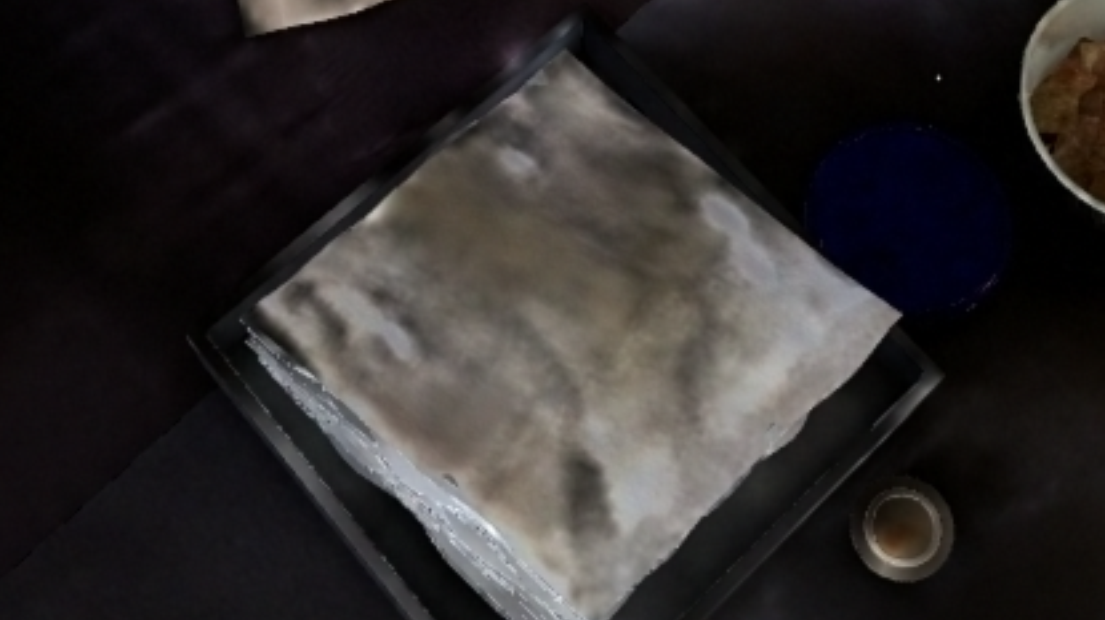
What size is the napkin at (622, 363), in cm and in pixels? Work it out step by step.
Real size ~ 16.9 cm
Edge pixels: (407, 178), (747, 470)
Size in the image = sqrt((747 - 407)**2 + (470 - 178)**2) = 448 px
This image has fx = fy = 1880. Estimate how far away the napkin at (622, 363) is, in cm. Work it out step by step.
Distance = focal length * real size / size in the image = 1880 * 16.9 / 448 = 70.9 cm
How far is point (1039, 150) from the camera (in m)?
0.766
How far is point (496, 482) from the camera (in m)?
0.675
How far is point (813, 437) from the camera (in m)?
0.768
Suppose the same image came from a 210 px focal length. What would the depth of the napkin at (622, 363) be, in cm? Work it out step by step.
Distance = focal length * real size / size in the image = 210 * 16.9 / 448 = 7.9 cm
